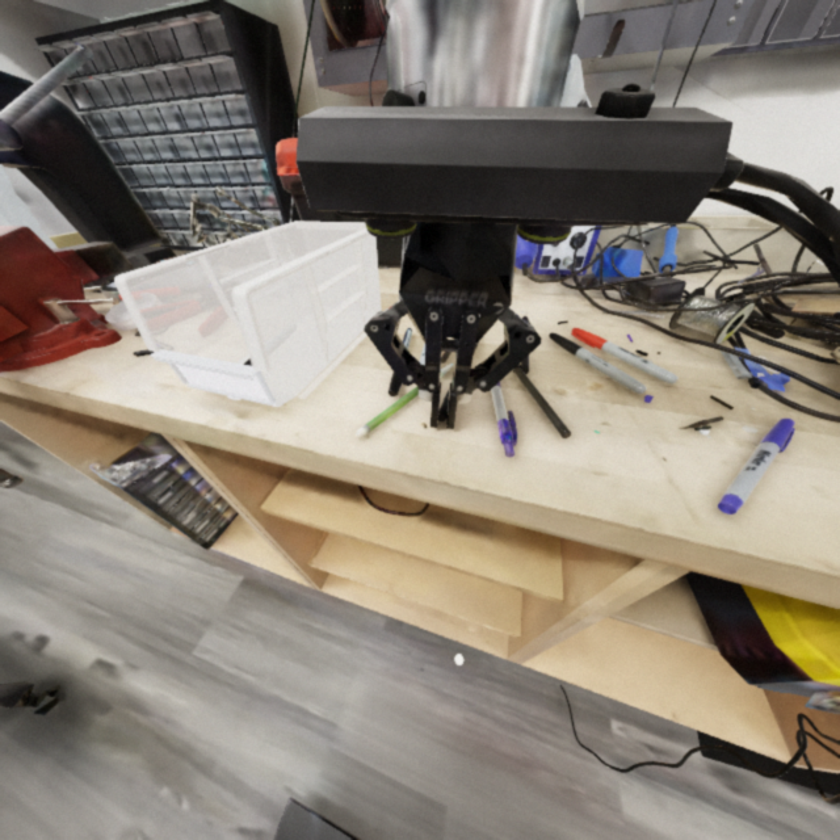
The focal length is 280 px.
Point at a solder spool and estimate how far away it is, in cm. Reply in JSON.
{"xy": [709, 324], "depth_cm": 34.3}
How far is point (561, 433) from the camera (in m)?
0.25
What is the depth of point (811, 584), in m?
0.18
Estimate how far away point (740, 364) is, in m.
0.31
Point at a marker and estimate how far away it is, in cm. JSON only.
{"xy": [730, 504], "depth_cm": 18.9}
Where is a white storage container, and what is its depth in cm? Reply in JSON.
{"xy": [289, 309], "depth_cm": 26.6}
